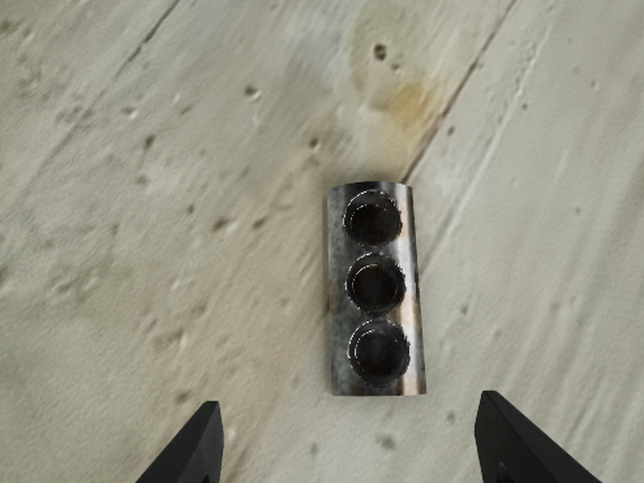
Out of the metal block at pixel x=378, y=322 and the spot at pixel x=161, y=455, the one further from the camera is the metal block at pixel x=378, y=322.
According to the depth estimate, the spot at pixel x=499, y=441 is 9.8 cm from the camera.
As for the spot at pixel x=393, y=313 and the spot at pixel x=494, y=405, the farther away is the spot at pixel x=393, y=313.
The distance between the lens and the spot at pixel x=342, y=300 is 17.0 cm.
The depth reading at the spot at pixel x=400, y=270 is 17.1 cm.
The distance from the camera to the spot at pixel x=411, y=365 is 16.3 cm.
